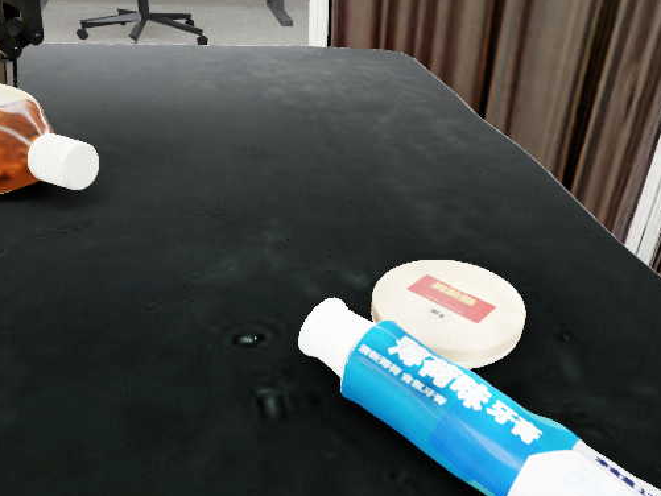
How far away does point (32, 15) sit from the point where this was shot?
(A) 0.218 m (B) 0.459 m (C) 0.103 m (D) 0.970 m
(B) 0.459 m
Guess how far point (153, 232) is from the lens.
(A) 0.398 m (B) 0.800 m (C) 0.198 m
(A) 0.398 m
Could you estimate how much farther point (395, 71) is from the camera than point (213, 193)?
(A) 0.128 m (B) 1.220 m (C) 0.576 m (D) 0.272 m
(D) 0.272 m
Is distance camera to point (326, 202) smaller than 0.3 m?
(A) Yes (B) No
(B) No
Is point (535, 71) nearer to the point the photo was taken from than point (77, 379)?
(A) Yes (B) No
(B) No
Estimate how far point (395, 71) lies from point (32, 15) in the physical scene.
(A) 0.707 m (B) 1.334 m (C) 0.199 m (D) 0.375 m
(D) 0.375 m
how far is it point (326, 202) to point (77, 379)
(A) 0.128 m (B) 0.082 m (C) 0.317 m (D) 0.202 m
(D) 0.202 m
